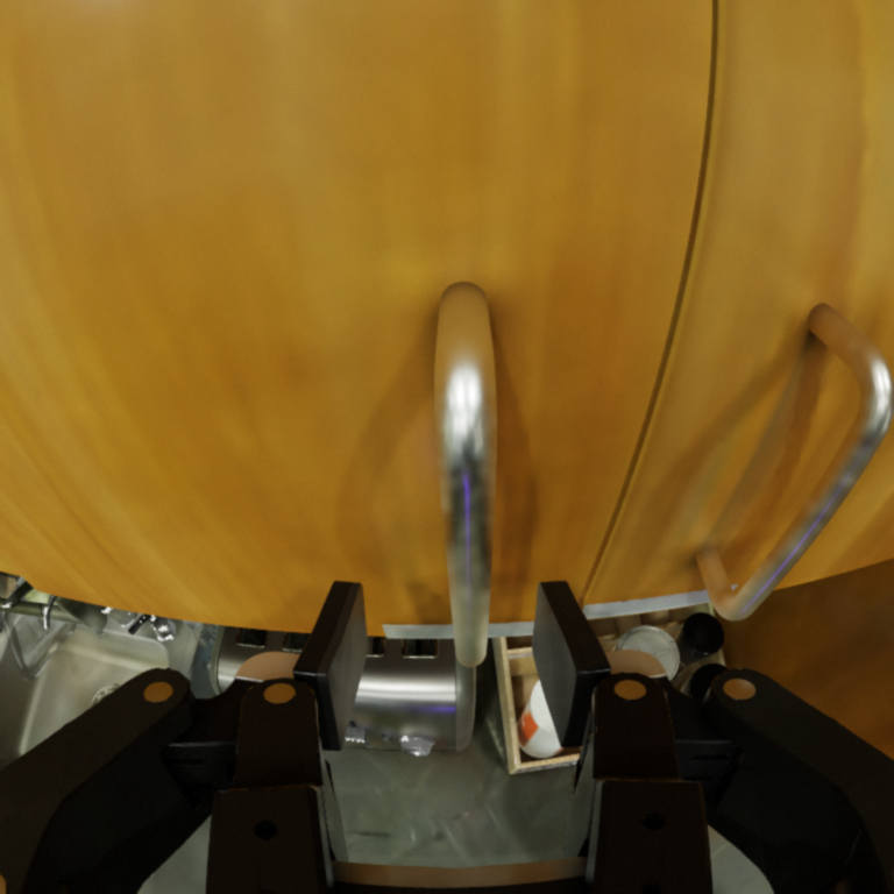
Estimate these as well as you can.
(1) how far left or right do the fingers have to go to be in line with point (360, 513)
Solution: 0.025 meters to the left
(2) How far to go forward till I'm level with point (546, 482)?
Solution: around 0.011 meters
(3) sideways offset point (728, 588) vs gripper
Solution: 0.096 meters to the right
(4) What side-to-side motion aligns the claw with point (546, 482)?
Solution: 0.024 meters to the right
